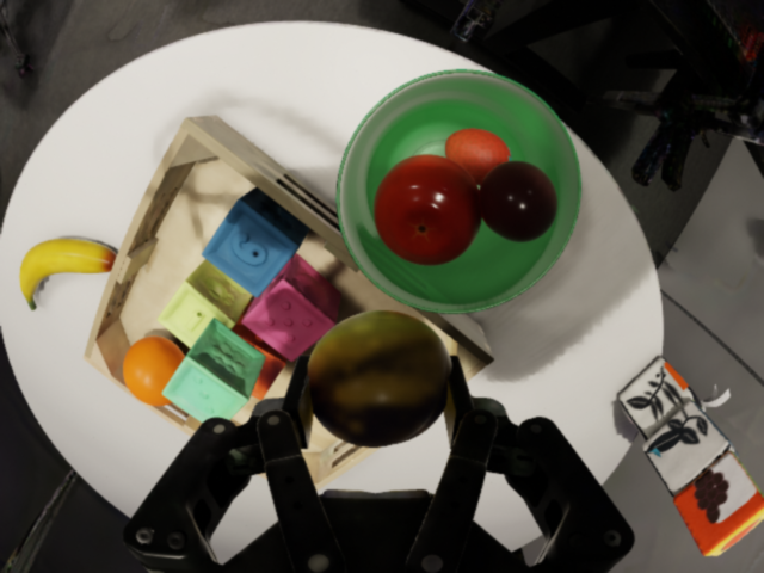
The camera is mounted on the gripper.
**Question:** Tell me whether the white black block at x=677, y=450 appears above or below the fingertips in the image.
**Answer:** below

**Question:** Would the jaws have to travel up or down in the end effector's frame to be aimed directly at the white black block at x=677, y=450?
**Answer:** down

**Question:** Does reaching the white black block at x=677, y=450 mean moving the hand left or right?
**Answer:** right

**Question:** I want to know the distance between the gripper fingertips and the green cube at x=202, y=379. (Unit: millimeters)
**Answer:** 146 mm

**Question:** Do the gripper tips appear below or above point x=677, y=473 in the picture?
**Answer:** above

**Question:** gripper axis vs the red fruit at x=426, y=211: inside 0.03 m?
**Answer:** no

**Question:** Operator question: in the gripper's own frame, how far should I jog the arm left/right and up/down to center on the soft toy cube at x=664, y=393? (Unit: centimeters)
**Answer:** 32.9 cm to the right / 15.1 cm down

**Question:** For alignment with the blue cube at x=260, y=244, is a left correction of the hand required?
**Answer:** yes

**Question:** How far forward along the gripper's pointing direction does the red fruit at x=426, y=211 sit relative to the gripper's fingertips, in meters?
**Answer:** 0.083 m

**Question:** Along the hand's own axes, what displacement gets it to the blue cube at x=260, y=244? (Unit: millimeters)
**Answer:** 83 mm to the left / 24 mm up / 104 mm forward

